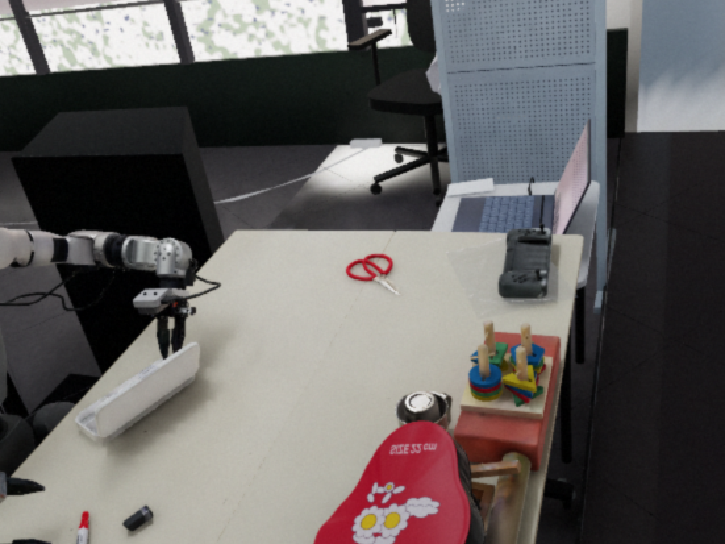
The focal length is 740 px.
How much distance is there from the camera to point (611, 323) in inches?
98.33

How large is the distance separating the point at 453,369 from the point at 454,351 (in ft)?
0.16

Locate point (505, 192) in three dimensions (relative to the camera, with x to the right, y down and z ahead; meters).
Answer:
(0.403, -0.222, 2.089)

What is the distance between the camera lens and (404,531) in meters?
0.83

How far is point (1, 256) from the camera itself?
3.956ft

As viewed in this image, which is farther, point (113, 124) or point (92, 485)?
point (113, 124)

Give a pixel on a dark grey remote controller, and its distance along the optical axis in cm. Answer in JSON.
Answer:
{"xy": [523, 254], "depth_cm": 142.4}

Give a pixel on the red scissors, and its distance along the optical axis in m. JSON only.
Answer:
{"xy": [384, 278], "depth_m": 1.478}

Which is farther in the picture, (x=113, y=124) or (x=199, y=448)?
(x=113, y=124)

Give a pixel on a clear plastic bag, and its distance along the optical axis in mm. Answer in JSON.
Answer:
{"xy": [476, 264], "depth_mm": 1475}

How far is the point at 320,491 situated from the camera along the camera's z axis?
1.03m

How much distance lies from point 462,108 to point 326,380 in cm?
143.0

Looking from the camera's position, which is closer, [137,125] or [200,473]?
[200,473]

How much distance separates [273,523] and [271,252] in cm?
76.7

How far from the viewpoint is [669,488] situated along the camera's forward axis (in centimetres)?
189.6

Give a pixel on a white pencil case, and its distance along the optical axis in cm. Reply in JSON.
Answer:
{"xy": [157, 382], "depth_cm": 118.8}

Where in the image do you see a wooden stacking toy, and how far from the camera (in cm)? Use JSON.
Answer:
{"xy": [530, 410], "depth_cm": 101.9}

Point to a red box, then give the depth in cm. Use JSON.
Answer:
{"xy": [471, 430], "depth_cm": 101.9}

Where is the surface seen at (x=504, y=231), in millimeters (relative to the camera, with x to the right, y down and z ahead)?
(358, -103, 1872)

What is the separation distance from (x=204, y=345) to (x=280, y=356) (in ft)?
0.54

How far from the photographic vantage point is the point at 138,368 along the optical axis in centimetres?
134.7

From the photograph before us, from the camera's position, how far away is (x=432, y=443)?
90.3 centimetres

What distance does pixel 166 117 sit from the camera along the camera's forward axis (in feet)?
7.67
